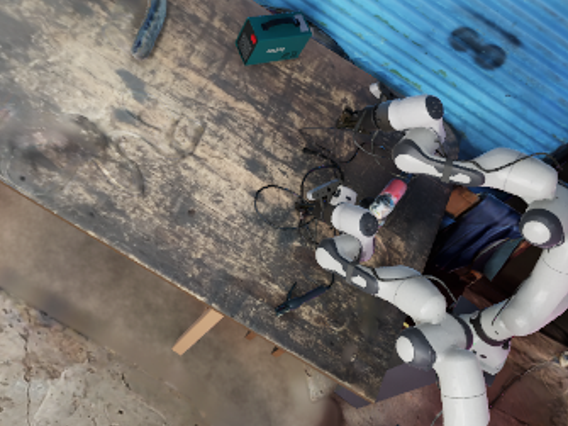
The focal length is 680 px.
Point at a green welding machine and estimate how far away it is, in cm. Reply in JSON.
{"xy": [282, 44], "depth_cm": 244.3}
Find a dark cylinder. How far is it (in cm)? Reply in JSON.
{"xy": [144, 44], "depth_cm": 232.2}
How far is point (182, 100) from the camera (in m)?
2.358
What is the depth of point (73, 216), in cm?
208.0
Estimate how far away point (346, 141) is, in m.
2.512
